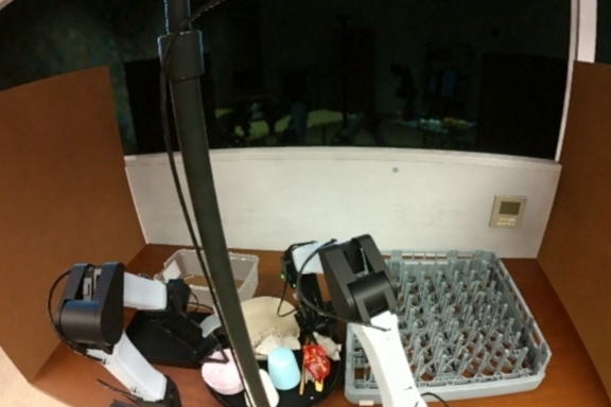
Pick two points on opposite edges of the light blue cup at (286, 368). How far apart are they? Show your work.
Actual span ≈ 6.8 cm
Opposite edges: (268, 368), (298, 368)
Span in pixels = 298 - 268 = 30 px
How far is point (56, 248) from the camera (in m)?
0.82
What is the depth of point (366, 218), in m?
1.16
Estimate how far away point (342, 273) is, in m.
0.50
